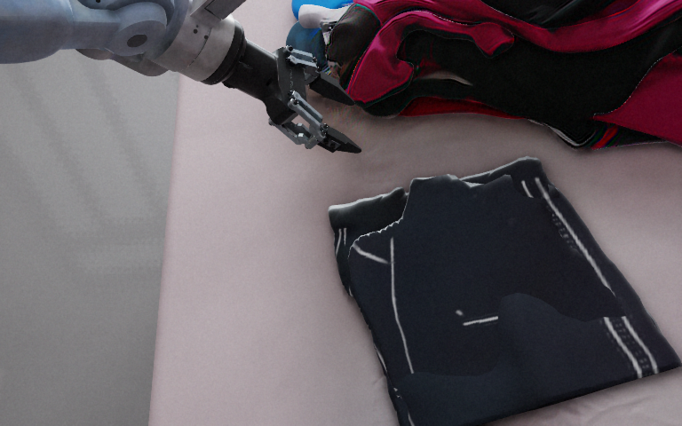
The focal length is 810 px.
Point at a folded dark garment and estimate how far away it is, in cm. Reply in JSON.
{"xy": [468, 273], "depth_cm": 91.0}
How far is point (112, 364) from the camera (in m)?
1.51
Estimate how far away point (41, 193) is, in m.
1.83
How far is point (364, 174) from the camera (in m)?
1.04
